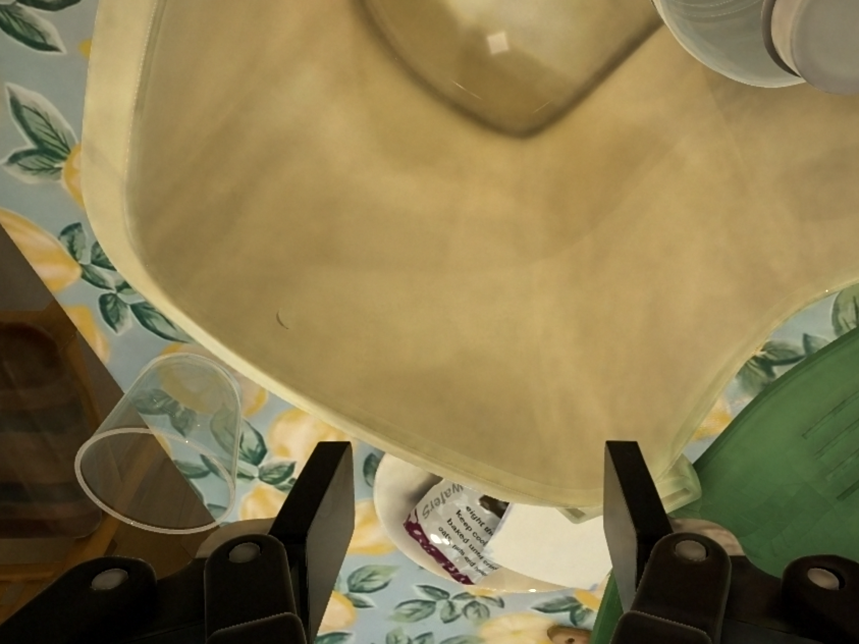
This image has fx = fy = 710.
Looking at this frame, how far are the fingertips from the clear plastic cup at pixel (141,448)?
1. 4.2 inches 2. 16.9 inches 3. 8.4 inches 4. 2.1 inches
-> 2
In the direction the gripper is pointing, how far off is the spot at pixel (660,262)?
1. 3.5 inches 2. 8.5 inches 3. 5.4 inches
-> 1
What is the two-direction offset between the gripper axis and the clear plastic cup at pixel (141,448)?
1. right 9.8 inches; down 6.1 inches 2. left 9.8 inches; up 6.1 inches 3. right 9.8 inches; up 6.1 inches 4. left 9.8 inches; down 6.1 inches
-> 4
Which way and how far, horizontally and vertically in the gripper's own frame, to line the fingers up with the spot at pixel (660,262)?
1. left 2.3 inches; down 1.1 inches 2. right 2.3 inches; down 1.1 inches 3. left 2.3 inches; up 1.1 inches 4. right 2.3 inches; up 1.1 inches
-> 4
